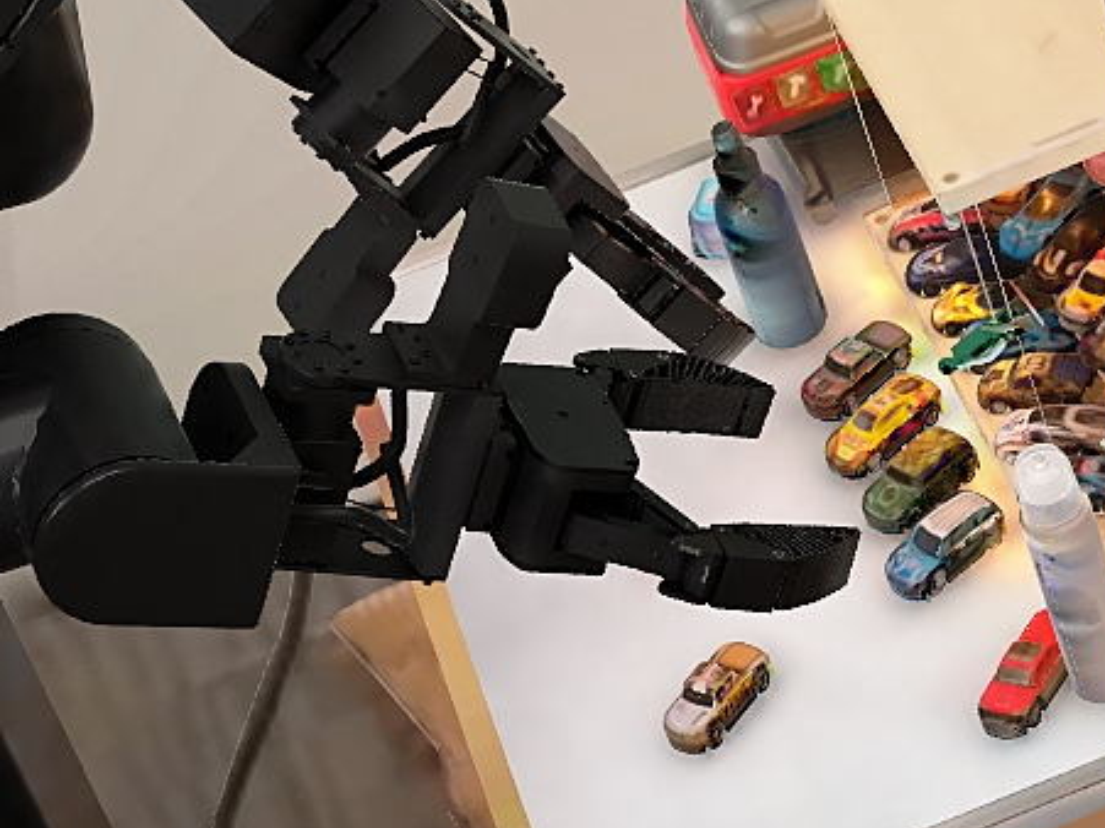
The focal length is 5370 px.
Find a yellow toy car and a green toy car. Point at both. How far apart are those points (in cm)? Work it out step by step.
Yellow toy car: at (897, 420), depth ≈ 272.1 cm
Green toy car: at (932, 469), depth ≈ 267.8 cm
Gap across the image ≈ 2.9 cm
Depth gap = 272.1 − 267.8 = 4.3 cm
Straight-line distance = √(gap across the image² + depth gap²) = √(2.9² + 4.3²) = 5.2 cm
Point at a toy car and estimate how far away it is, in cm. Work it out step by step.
Location: (971, 535)
Edges: (889, 587), (994, 503)
Span in pixels = √((994 − 889)² + (587 − 503)²) = 134 px
Actual span ≈ 6.6 cm
Distance from the camera = focal length × actual span / span in pixels = 5370 × 6.6 / 134 = 264.5 cm
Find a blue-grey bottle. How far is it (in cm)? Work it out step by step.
Location: (780, 270)
Edges: (725, 245), (796, 221)
Span in pixels = √((796 − 725)² + (245 − 221)²) = 75 px
Actual span ≈ 3.9 cm
Distance from the camera = focal length × actual span / span in pixels = 5370 × 3.9 / 75 = 279.2 cm
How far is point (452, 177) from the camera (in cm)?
261.3
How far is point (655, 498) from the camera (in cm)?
223.1
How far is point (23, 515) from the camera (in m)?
2.108
